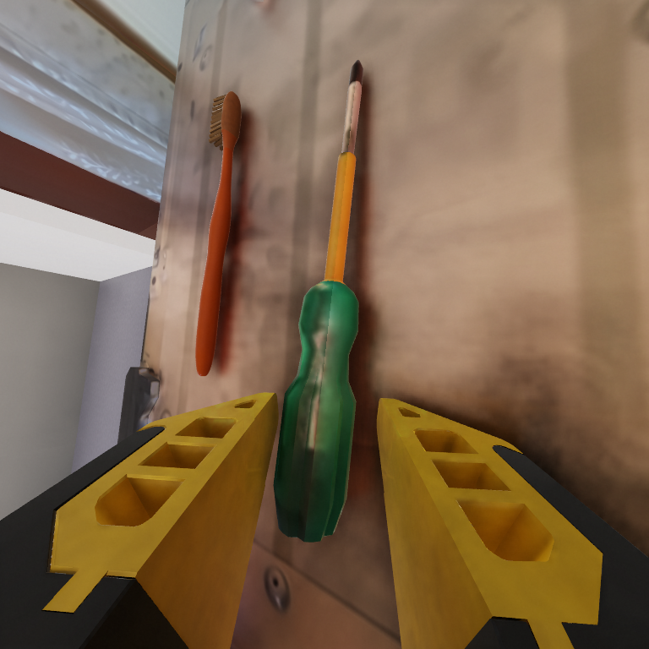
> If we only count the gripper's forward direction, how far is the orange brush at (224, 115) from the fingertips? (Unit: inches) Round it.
Around 5 inches to go.
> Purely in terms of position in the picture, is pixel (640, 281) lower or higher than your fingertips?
In the picture, pixel (640, 281) appears higher than the fingertips.
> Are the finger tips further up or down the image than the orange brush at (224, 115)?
The finger tips are further down in the image.
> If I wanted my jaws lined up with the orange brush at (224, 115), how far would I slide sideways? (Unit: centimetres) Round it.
7 centimetres to the left to line up with the orange brush at (224, 115).
